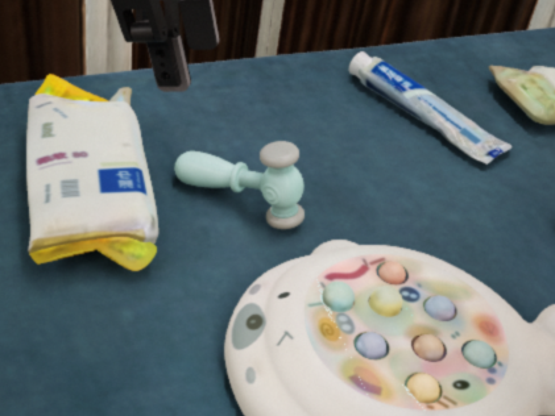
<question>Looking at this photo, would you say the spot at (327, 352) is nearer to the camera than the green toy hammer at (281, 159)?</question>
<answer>yes</answer>
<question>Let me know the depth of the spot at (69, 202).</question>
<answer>approximately 613 mm</answer>
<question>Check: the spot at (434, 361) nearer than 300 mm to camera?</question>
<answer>no</answer>
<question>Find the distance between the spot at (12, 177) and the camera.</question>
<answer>approximately 704 mm</answer>
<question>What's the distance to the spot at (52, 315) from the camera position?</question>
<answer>approximately 593 mm</answer>
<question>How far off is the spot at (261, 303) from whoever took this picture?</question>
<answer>approximately 583 mm</answer>
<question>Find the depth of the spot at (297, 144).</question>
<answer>approximately 800 mm</answer>
